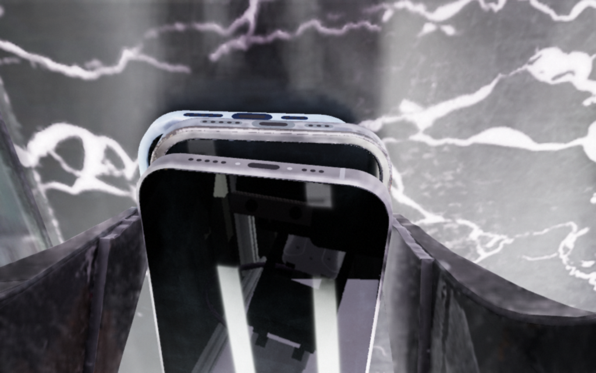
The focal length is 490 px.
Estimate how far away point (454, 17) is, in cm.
15.2
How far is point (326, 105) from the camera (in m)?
0.17
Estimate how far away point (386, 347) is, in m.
0.23
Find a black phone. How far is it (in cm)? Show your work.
Position in the image: (224, 224)
Opposite edges: (146, 263), (386, 263)
Size in pixels = 386 - 146 = 240 px
Actual size: about 7.1 cm
Depth = focal length * actual size / size in pixels = 490 * 7.1 / 240 = 14.5 cm
